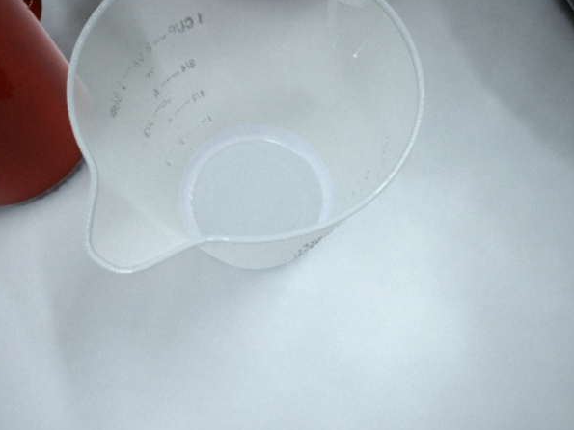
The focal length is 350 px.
distance camera the clear measuring cup at [169, 81]
Use inches. Number only.
4.7
distance camera pixel [200, 317]
Use inches. Number only.
5.7
distance camera pixel [266, 363]
Use inches. Number only.
5.6
distance camera pixel [560, 32]
Use inches. Number only.
8.2
distance camera pixel [271, 307]
Use inches. Number only.
5.8
distance camera pixel [7, 74]
Use inches. Number only.
4.3
